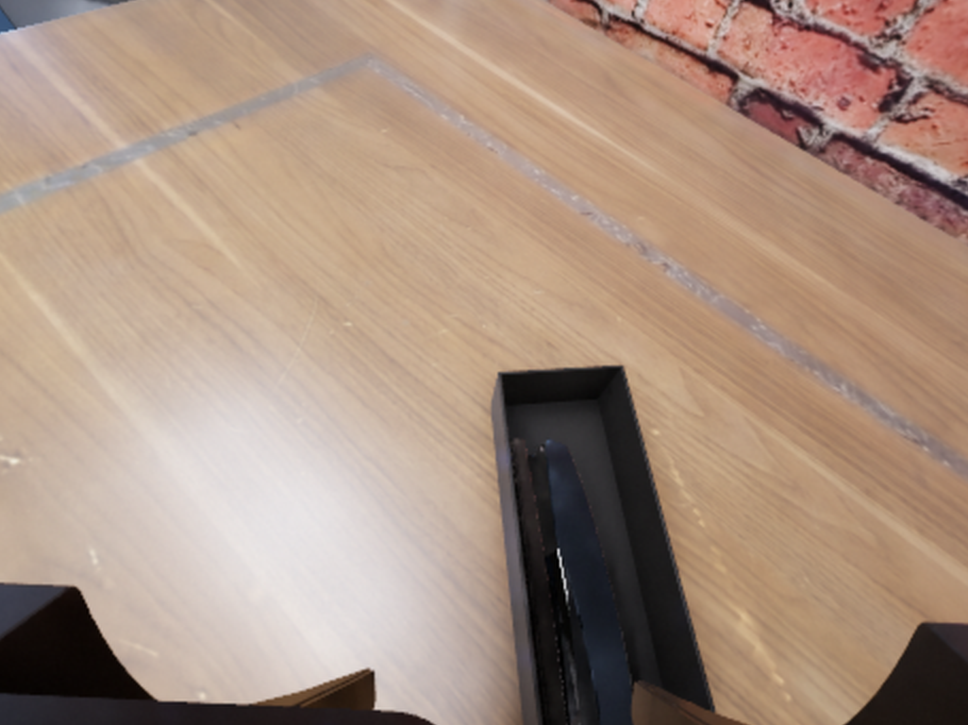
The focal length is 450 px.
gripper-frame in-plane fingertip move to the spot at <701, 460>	12 cm right, 2 cm down
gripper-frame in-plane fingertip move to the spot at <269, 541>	13 cm left, 4 cm down
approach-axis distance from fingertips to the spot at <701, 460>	18 cm
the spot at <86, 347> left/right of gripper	Left
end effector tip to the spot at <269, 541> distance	18 cm
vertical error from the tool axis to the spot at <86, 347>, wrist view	6 cm up
